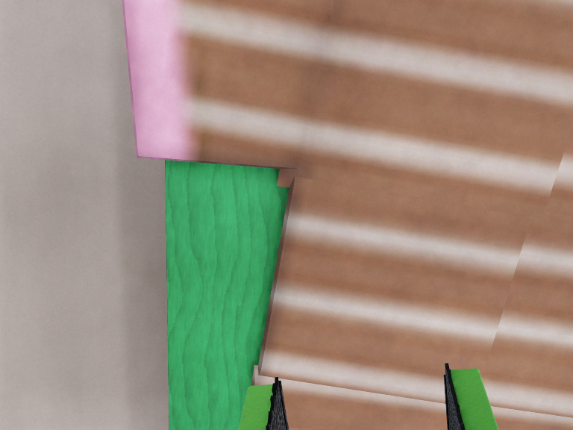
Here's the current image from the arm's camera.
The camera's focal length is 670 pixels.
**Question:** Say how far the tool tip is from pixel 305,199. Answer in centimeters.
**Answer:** 7.2

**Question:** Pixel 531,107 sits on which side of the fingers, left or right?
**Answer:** right

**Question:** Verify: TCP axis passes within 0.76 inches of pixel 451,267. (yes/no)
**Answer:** no

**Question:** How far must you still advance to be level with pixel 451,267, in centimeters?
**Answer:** 6.4

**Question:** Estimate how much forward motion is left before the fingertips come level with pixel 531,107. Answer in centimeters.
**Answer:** 6.4

